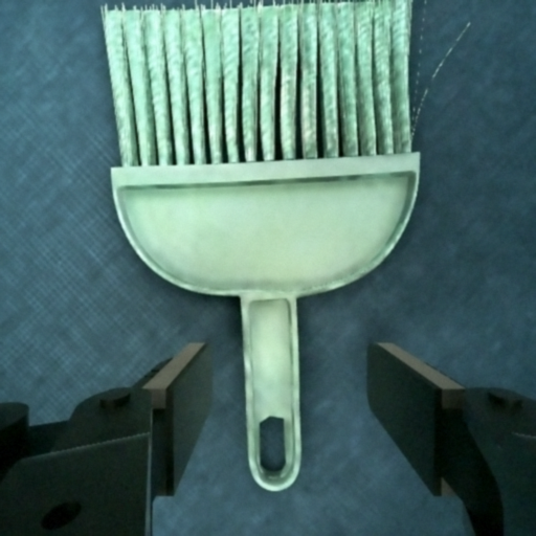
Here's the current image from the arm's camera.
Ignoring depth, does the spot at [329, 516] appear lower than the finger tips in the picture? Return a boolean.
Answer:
True
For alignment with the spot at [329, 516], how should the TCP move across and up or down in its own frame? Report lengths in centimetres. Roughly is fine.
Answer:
right by 2, down by 7
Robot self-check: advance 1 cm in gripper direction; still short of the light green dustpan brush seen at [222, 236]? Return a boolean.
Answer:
True
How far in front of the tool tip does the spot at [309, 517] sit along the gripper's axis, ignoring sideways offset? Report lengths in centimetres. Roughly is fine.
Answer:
3
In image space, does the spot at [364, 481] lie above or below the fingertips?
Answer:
Below
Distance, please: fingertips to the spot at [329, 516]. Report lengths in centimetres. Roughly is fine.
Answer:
8
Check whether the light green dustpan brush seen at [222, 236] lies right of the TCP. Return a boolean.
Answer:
False
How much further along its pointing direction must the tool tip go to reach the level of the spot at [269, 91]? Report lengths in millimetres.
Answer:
20
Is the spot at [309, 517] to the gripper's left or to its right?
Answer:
right
